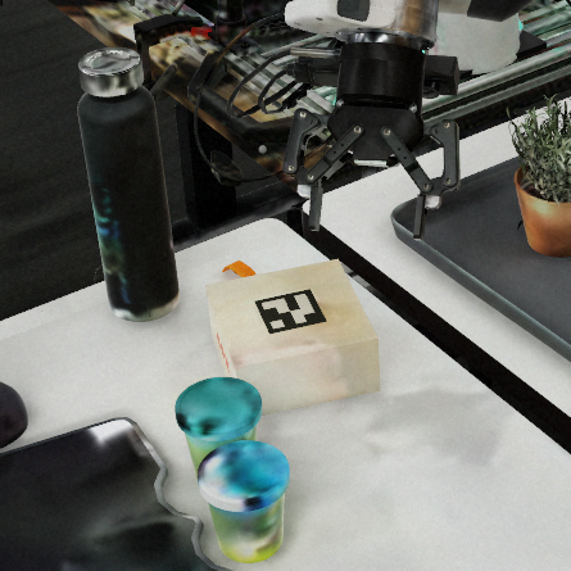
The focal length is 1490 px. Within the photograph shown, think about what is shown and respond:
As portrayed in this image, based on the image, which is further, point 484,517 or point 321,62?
point 321,62

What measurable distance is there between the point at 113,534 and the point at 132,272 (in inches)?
11.88

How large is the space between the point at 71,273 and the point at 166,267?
1.474 m

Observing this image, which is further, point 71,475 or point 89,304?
point 89,304

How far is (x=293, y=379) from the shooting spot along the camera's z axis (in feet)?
4.311

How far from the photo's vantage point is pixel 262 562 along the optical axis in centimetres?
118.1

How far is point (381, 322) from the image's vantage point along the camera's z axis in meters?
1.431

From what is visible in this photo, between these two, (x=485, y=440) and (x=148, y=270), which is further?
(x=148, y=270)

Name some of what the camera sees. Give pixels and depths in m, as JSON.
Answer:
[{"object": "potted plant", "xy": [567, 204], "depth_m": 1.426}, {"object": "small container", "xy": [241, 544], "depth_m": 1.164}, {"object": "beige box", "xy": [289, 334], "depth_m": 1.324}, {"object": "black flask", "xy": [128, 193], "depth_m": 1.367}, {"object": "black tablet", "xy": [105, 556], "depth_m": 1.185}]

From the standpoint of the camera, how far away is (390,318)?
143.5 cm

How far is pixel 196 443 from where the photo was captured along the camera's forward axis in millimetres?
1217

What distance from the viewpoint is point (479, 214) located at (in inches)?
61.23

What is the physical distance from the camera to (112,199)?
4.504ft

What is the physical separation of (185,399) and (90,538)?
13.6 centimetres

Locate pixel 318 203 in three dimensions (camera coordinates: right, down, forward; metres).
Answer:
(0.029, -0.071, 1.286)

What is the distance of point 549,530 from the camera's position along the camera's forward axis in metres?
1.189

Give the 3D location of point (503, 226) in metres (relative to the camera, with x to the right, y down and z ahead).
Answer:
(0.226, -0.061, 1.534)

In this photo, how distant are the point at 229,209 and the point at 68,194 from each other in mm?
504
